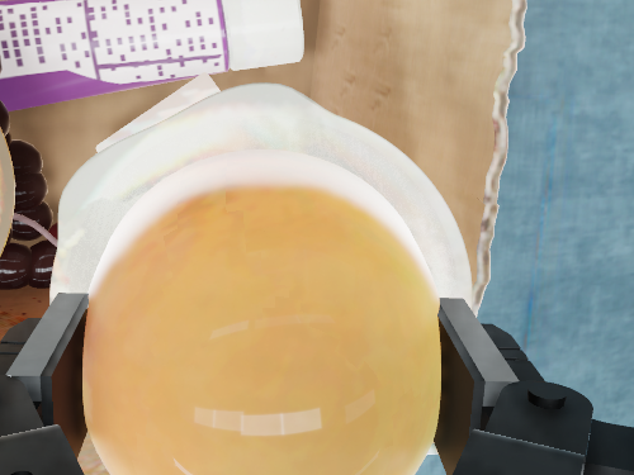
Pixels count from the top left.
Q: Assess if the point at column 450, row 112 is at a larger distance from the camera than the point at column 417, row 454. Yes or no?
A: Yes.
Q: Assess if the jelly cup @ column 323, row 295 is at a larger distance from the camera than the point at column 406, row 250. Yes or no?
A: No.
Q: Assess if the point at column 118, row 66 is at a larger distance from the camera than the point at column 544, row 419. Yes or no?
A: Yes.
